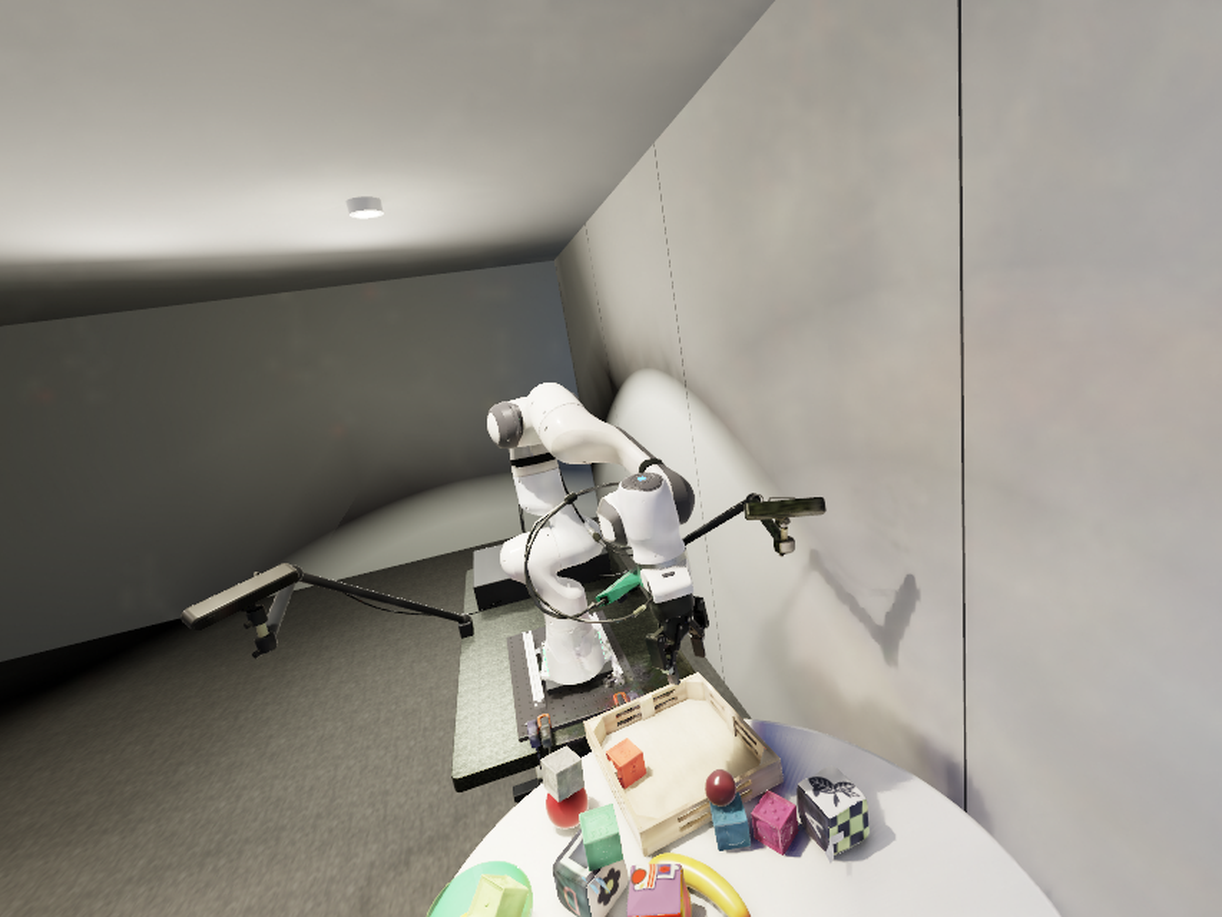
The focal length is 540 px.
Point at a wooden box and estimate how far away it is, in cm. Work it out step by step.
Position in the image: (674, 757)
Opposite edges: (611, 790), (746, 723)
Size in pixels = sqrt((746 - 611)^2 + (790 - 723)^2) = 151 px
Physical size: about 28.4 cm
Depth = focal length * physical size / size in pixels = 540 * 28.4 / 151 = 101.6 cm
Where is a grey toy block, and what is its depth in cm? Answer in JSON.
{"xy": [560, 771], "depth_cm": 91.9}
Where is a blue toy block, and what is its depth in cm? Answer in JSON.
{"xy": [729, 815], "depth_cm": 87.3}
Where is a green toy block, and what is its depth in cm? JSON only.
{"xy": [606, 838], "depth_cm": 78.7}
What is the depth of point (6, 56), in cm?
111.4
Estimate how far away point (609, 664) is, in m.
1.39
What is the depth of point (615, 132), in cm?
207.7
